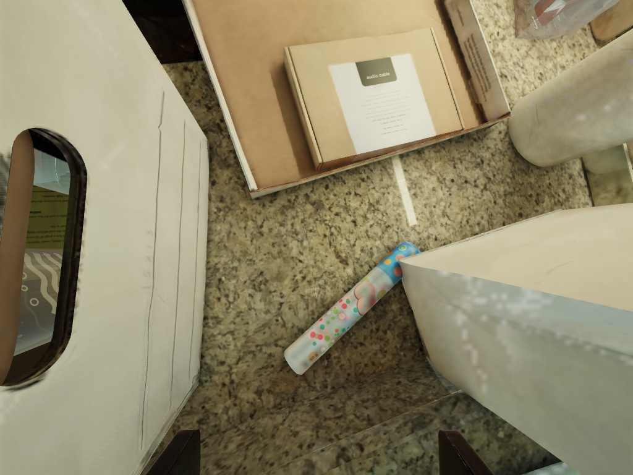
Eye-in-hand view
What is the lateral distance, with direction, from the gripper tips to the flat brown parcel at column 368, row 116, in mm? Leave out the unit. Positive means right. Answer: 71
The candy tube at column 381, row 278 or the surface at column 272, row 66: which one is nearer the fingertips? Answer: candy tube
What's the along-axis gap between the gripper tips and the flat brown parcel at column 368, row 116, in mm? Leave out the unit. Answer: 197
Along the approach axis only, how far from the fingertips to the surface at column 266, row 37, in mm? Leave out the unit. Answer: 199
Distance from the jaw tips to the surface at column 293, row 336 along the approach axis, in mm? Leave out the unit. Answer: 207
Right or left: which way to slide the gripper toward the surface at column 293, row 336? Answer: left
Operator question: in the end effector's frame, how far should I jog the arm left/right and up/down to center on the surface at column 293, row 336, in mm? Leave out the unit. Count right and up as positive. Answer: (-31, -39)
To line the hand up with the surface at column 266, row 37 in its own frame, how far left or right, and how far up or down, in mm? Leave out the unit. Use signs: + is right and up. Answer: (-71, 377)
